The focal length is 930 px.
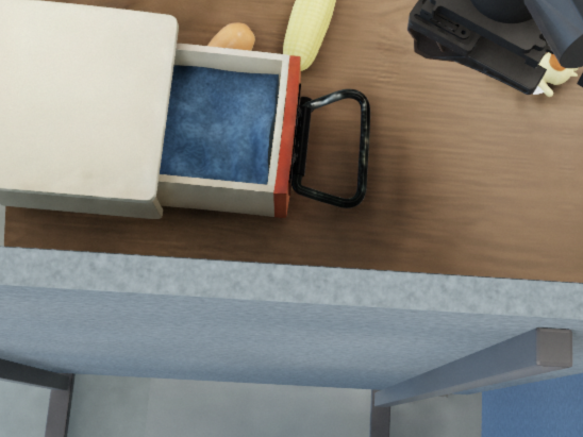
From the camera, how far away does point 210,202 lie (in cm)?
77.6

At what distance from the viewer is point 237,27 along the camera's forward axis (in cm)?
81.0

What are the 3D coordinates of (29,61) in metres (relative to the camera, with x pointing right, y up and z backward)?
(-0.199, 0.120, -0.725)

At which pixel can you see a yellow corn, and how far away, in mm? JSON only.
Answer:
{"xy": [305, 19], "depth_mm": 810}

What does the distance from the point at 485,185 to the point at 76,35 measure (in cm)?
36.5

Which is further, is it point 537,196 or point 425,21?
point 537,196

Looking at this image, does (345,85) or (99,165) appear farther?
(345,85)

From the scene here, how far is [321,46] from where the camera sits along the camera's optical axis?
0.840 meters

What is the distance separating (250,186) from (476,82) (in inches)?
9.83

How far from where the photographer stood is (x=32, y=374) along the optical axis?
1254mm

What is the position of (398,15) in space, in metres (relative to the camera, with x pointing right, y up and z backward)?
(0.098, 0.188, -0.848)

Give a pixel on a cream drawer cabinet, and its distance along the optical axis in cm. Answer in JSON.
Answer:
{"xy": [90, 147], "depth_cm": 71.1}

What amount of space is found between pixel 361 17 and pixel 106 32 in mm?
240

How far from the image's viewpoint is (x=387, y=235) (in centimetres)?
80.3

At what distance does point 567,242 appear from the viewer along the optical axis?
2.633ft

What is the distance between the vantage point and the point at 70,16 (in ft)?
2.406

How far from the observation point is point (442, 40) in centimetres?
62.9

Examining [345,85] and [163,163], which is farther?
[345,85]

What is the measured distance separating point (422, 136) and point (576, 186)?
14.4 centimetres
